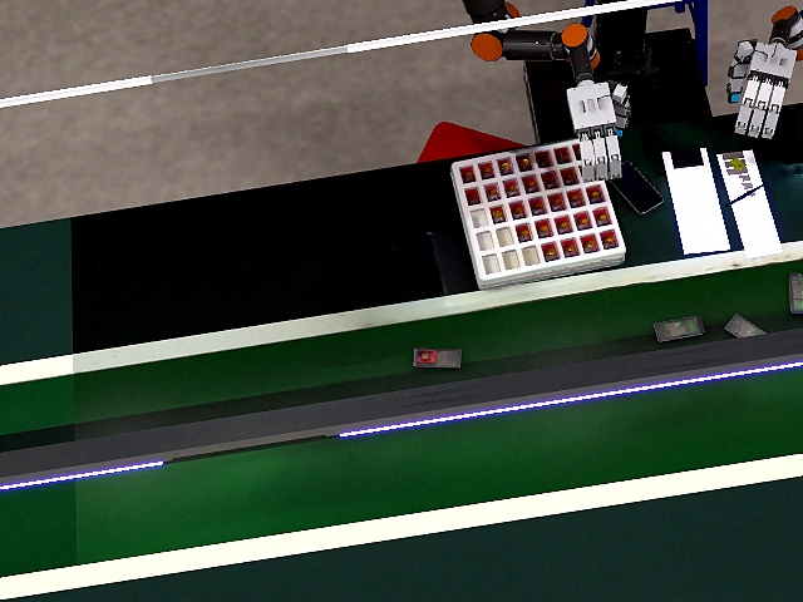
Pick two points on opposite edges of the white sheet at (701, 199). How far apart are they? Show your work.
True size ≈ 11.4 cm
Edges: (673, 205), (717, 196)
Size in the image = √((717 - 673)² + (205 - 196)²) = 45 px
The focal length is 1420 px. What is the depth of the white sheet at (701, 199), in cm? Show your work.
Distance from the camera = focal length × true size / size in the image = 1420 × 11.4 / 45 = 359.7 cm
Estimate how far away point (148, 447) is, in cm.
205.4
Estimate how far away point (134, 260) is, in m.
3.636
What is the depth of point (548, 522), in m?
3.194
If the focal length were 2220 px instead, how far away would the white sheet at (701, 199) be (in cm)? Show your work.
Distance from the camera = focal length × true size / size in the image = 2220 × 11.4 / 45 = 562.4 cm
